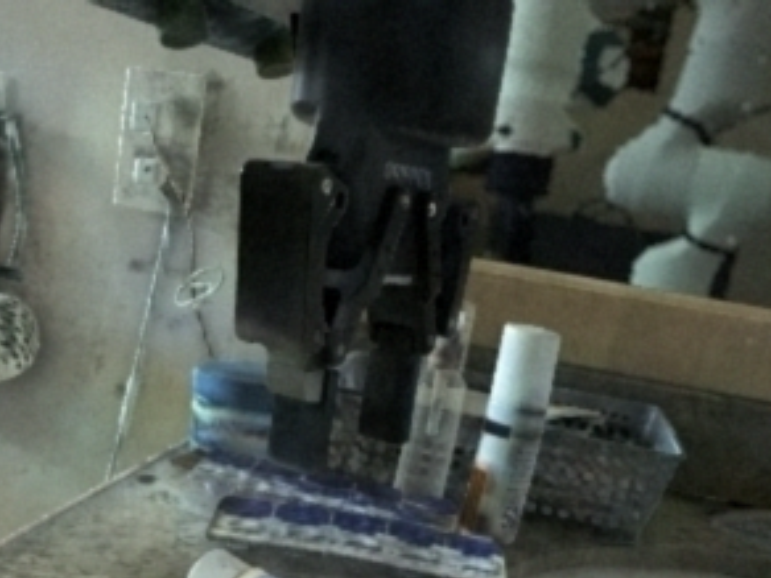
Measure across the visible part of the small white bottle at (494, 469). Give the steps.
Real size ≈ 3.3 cm
Opposite edges: (473, 464), (530, 478)
Size in the image = √((530 - 473)² + (478 - 464)²) = 59 px
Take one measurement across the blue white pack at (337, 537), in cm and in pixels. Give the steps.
Real size ≈ 14.7 cm
Opposite edges: (214, 516), (503, 566)
Size in the image = √((503 - 214)² + (566 - 516)²) = 293 px
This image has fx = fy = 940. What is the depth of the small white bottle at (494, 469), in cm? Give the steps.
Distance = focal length × real size / size in the image = 940 × 3.3 / 59 = 52.6 cm
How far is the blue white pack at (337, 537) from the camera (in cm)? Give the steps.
Distance = focal length × real size / size in the image = 940 × 14.7 / 293 = 47.2 cm
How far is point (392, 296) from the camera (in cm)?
37.2
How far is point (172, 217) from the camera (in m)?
0.78
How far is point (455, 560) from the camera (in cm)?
46.3
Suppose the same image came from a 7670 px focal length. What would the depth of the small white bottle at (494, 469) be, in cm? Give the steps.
Distance = focal length × real size / size in the image = 7670 × 3.3 / 59 = 429.0 cm
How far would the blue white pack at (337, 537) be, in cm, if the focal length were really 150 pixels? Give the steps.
Distance = focal length × real size / size in the image = 150 × 14.7 / 293 = 7.5 cm
